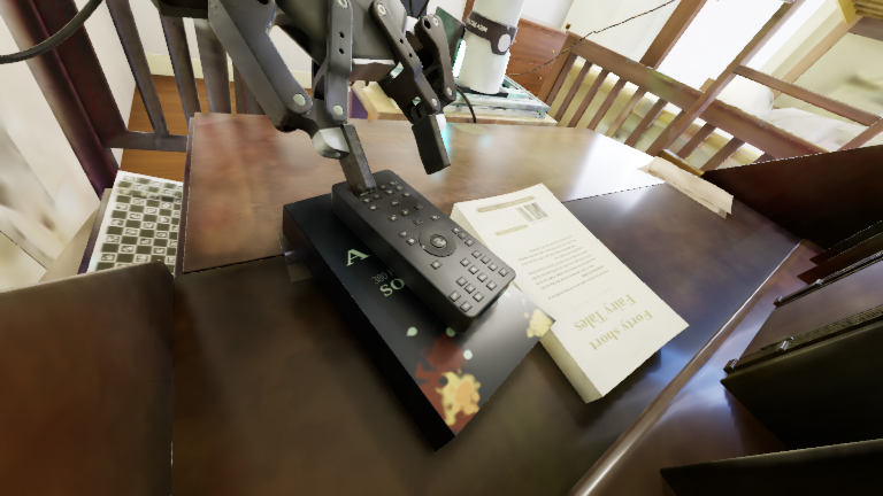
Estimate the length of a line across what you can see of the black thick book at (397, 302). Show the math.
Physical span ≈ 19.4 cm
Opposite edges: (284, 204), (497, 388)
Apparent span = √((497 - 284)² + (388 - 204)²) = 281 px
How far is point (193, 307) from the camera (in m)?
0.171
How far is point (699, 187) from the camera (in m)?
0.586
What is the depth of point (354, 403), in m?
0.159
